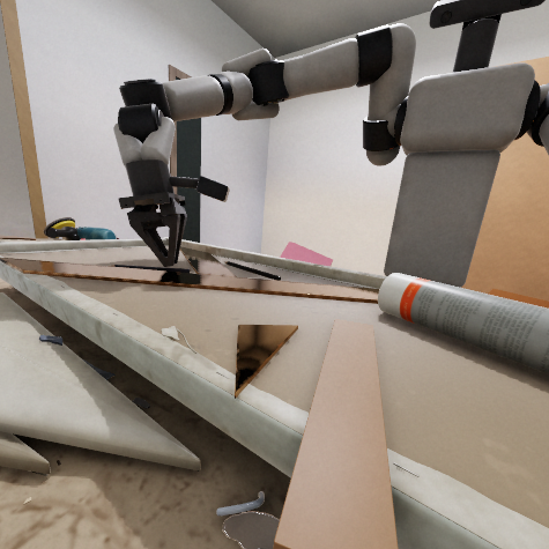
Q: Estimate depth: the pale pointed slab located at 14,451. Measure in cm.
A: About 15.8 cm
Q: So how far away from us is the brown wood strip located at 339,542 in this picture, in cm?
A: About 7.6 cm
Q: How far does the camera sit from the small triangular panel located at 256,342, in cm?
A: About 20.5 cm
Q: Between the broken glasses located at 249,531 and the surface at 461,249, which is nearer the lens?
A: The broken glasses located at 249,531
Q: Tell me: the surface at 8,251 or the surface at 477,395, which is nearer the camera?
A: The surface at 477,395
